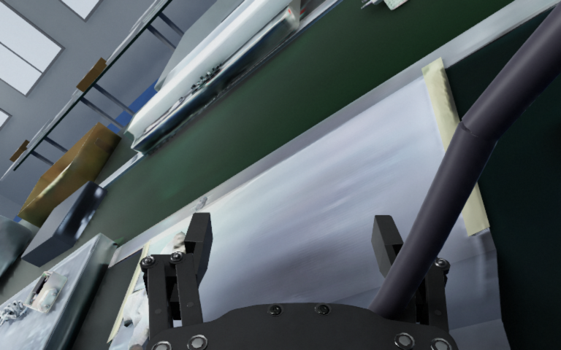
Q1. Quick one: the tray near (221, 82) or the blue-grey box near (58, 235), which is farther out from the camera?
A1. The blue-grey box.

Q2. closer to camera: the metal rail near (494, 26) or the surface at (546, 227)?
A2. The surface at (546, 227).

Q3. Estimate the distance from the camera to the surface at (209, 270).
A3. 45.8 cm.

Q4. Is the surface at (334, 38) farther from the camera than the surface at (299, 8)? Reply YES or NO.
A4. NO.

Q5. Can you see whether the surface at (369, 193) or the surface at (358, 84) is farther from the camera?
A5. The surface at (358, 84).

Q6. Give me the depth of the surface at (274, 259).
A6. 38.8 cm.

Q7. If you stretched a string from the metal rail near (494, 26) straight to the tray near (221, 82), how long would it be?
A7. 53.9 cm.

